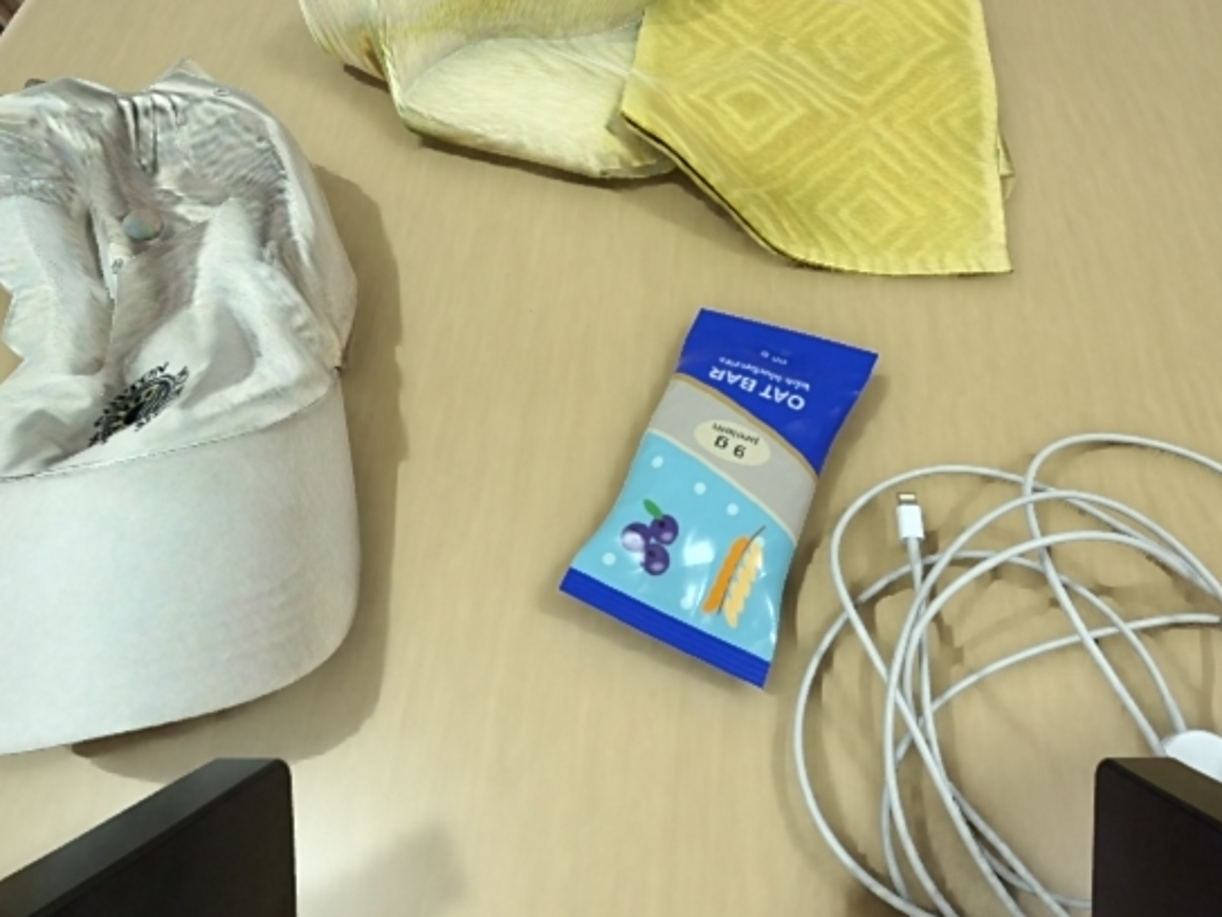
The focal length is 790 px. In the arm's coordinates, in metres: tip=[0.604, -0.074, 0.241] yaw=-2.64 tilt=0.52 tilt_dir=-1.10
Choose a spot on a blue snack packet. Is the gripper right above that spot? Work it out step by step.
Blue snack packet: at (724, 470)
Where the gripper would land: (680, 879)
Offset right in the image: about 0.014 m
Offset up in the image: about 0.127 m
Image right, in the arm's axes = (cos(yaw), sin(yaw)) = (cos(-2.64), sin(-2.64)) = (-0.877, -0.481)
Image up, in the arm's axes = (-sin(yaw), cos(yaw)) = (0.481, -0.877)
Move = offset right * image right + offset up * image up = 0.014 * (-0.877, -0.481) + 0.127 * (0.481, -0.877) = (0.049, -0.118) m
New position = tip + move = (0.604, -0.074) + (0.049, -0.118) = (0.653, -0.192) m
Distance to move = sqrt(0.049^2 + (-0.118)^2) = 0.128 m
Lined up (within 0.02 m)? 0.128 >= 0.02, so no
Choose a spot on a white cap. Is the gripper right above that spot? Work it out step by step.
White cap: at (245, 304)
Where the gripper would land: (680, 879)
Offset right in the image: about -0.141 m
Offset up in the image: about 0.169 m
Image right, in the arm's axes = (cos(yaw), sin(yaw)) = (cos(-2.64), sin(-2.64)) = (-0.877, -0.481)
Image up, in the arm's axes = (-sin(yaw), cos(yaw)) = (0.481, -0.877)
Move = offset right * image right + offset up * image up = -0.141 * (-0.877, -0.481) + 0.169 * (0.481, -0.877) = (0.205, -0.080) m
New position = tip + move = (0.604, -0.074) + (0.205, -0.080) = (0.809, -0.154) m
Distance to move = sqrt(0.205^2 + (-0.080)^2) = 0.220 m
Lined up (within 0.02 m)? 0.220 >= 0.02, so no
